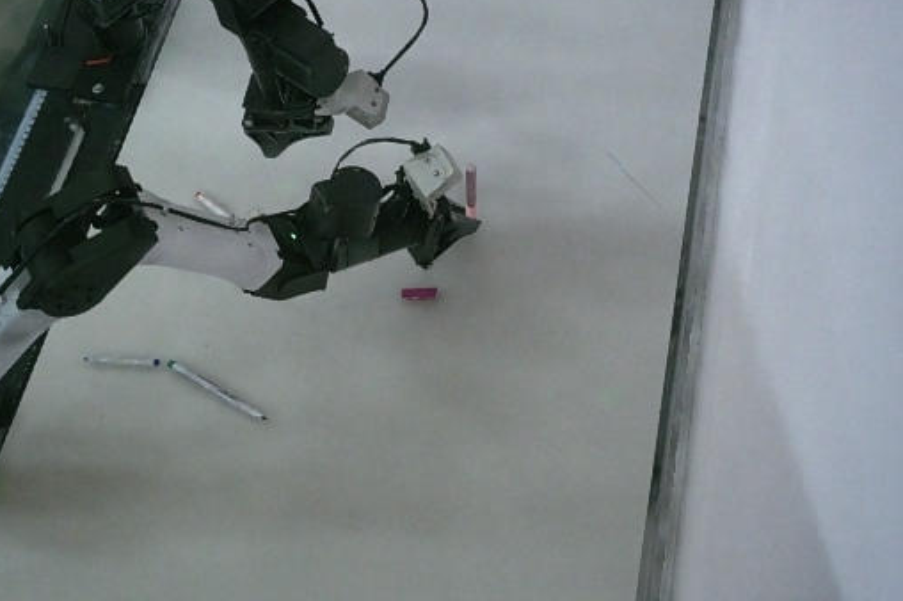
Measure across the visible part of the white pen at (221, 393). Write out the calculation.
Actual span ≈ 13.3 cm
Edges: (168, 362), (266, 419)
Span in the image = √((266 − 168)² + (419 − 362)²) = 113 px
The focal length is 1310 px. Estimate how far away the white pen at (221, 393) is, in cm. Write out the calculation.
Distance = focal length × actual span ÷ span in the image = 1310 × 13.3 ÷ 113 = 154.2 cm
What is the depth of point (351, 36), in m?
1.722
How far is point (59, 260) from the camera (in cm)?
118.0
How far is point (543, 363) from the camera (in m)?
1.462
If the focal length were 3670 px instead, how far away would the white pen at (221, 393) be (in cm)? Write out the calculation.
Distance = focal length × actual span ÷ span in the image = 3670 × 13.3 ÷ 113 = 432.0 cm
